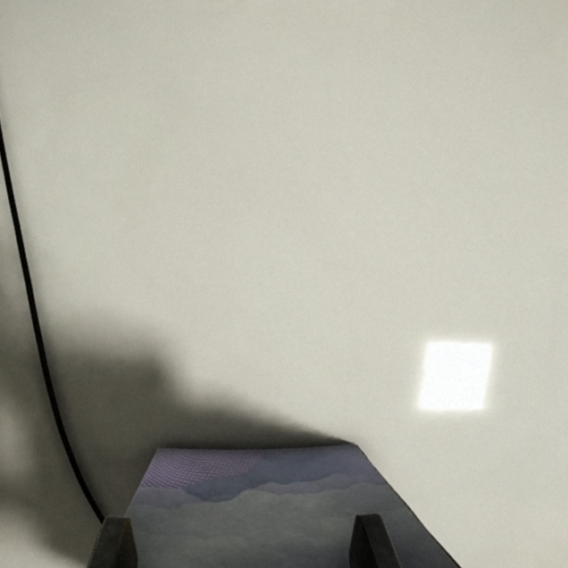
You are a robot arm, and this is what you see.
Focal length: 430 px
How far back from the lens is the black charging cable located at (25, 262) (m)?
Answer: 0.211m
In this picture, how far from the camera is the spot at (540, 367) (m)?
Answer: 0.248m
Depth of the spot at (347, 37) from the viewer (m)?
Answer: 0.238m
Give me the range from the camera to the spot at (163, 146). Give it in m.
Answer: 0.224m
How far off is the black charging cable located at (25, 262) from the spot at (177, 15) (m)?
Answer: 0.181m
